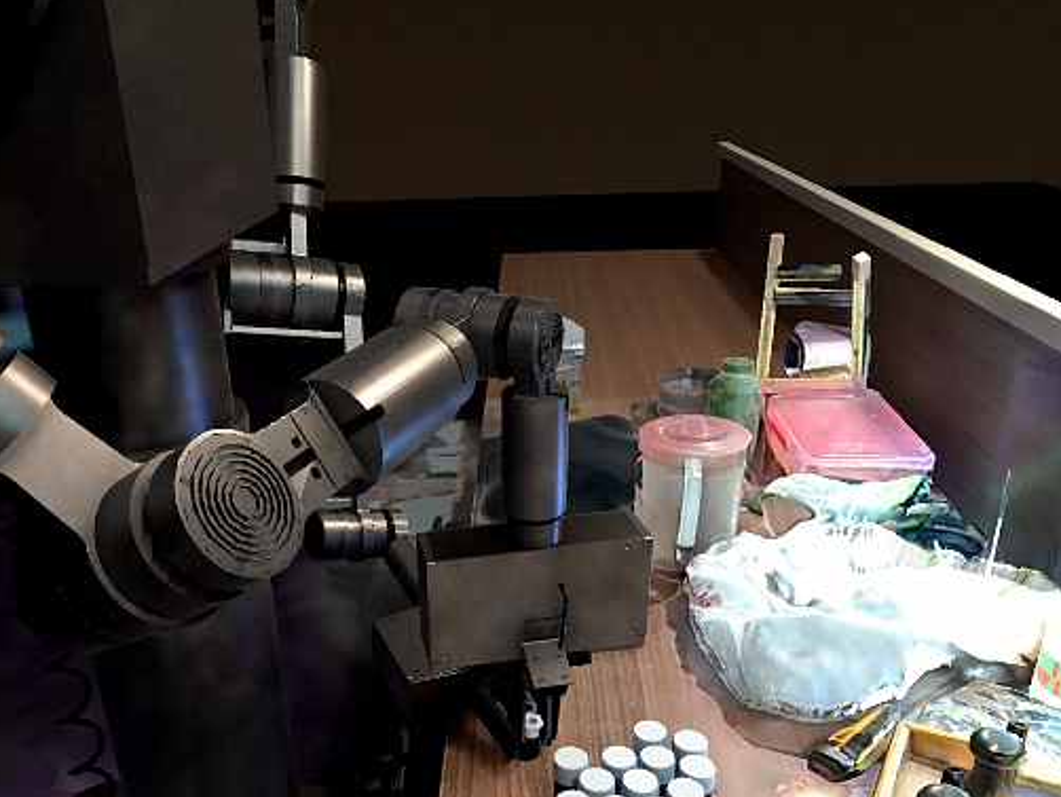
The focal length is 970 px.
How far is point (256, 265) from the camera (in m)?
0.927
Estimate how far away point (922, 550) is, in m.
0.983
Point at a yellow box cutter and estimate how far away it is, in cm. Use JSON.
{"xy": [865, 736], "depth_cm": 79.5}
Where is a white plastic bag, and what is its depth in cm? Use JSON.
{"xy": [825, 631], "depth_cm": 78.5}
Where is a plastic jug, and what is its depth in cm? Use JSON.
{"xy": [668, 508], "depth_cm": 102.4}
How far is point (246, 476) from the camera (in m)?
0.402
